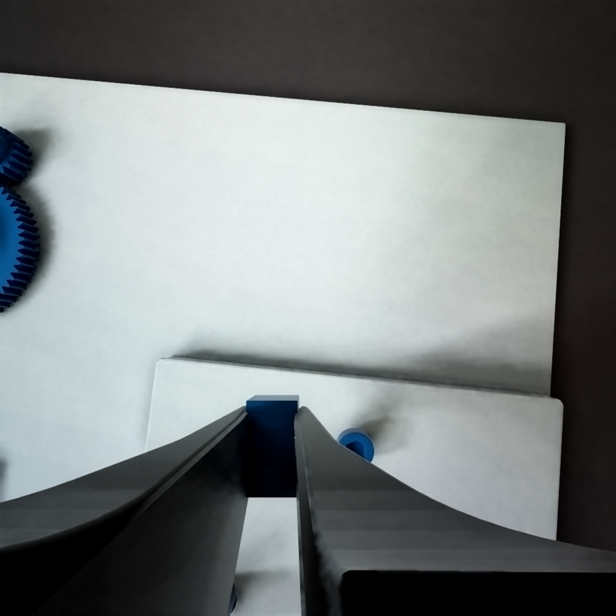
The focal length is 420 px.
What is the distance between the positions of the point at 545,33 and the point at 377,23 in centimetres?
7.4

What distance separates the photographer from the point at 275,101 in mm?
177

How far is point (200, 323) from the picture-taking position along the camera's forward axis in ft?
0.560

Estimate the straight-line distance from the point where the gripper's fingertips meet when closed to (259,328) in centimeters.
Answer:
6.7

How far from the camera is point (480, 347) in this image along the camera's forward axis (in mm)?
168

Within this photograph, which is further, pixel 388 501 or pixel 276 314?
pixel 276 314

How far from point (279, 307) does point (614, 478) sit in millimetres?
151

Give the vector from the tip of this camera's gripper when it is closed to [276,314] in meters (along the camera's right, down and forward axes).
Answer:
(-0.004, -0.026, 0.063)

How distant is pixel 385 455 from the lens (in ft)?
0.500

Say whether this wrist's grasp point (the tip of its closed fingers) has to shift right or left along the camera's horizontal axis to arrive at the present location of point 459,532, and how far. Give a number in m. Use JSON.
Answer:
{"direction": "right", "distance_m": 0.020}

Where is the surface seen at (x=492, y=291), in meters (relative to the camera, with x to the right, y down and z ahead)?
(0.074, -0.007, 0.170)

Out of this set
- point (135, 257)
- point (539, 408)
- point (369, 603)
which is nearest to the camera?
point (369, 603)

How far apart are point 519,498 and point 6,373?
202 millimetres

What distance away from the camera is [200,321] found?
17.1cm

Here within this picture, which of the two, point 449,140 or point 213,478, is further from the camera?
point 449,140

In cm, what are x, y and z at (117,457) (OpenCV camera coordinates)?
(-7.5, 5.9, 16.7)

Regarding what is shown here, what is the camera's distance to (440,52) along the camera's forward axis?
0.185 m

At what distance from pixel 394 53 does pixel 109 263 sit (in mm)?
152

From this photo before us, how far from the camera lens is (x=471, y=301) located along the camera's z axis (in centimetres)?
17.0

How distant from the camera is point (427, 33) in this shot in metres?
0.185

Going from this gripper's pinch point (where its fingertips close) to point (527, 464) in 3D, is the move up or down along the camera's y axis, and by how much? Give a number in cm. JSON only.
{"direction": "down", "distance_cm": 2.8}

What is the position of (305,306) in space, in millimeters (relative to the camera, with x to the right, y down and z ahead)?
(-1, -1, 171)

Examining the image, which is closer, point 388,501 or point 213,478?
point 388,501

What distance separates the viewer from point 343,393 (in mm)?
154

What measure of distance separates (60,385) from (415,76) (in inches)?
7.77

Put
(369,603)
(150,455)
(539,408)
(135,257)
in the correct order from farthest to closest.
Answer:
(135,257) → (539,408) → (150,455) → (369,603)
